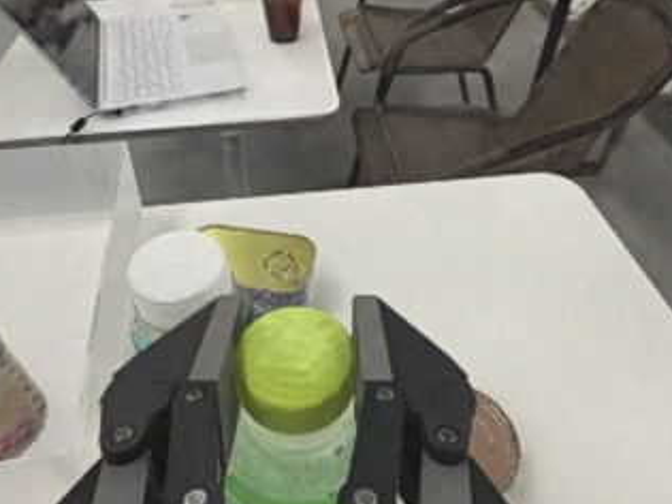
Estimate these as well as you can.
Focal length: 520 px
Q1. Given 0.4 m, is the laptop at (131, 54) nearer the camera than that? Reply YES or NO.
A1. NO

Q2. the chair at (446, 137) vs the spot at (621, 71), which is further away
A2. chair at (446, 137)

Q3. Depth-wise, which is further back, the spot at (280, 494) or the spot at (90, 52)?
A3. spot at (90, 52)

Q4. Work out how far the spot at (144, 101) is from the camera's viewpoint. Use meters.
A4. 0.80

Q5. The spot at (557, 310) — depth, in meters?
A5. 0.42

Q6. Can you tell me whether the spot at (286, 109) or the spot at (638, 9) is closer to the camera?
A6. spot at (286, 109)

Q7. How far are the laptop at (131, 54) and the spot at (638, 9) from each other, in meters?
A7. 0.98

